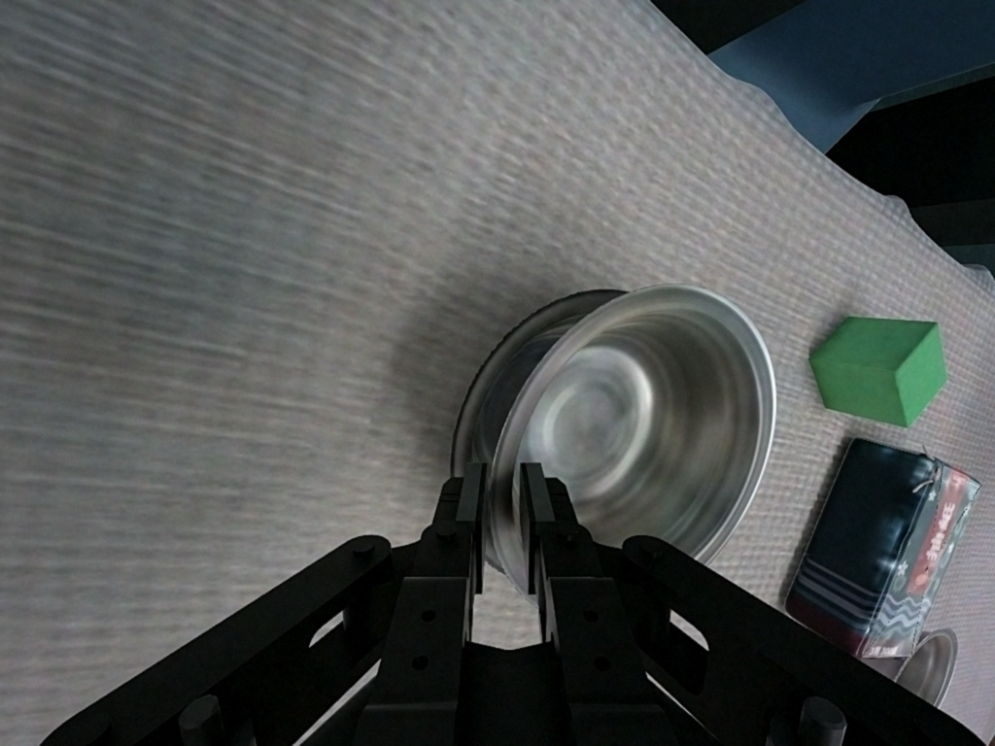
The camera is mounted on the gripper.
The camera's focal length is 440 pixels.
Question: Give the two-axis move, ignoring depth, that centers the gripper on the green cube. Report lengths in cm.
Answer: 23.6 centimeters right, then 1.2 centimeters up

Question: Measured only along the gripper's pointing direction, how far away from the fingertips is the green cube? Report lengths in cm.
Answer: 15.3 centimeters

